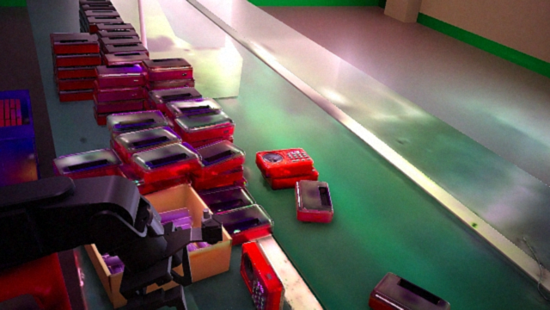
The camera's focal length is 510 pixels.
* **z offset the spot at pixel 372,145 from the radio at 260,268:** 0.565m
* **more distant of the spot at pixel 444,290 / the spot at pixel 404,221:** the spot at pixel 404,221
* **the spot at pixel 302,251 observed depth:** 0.935m
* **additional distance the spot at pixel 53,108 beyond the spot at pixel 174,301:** 0.742m
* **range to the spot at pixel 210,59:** 1.812m
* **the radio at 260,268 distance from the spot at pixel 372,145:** 0.660m
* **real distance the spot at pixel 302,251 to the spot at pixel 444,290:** 0.258m
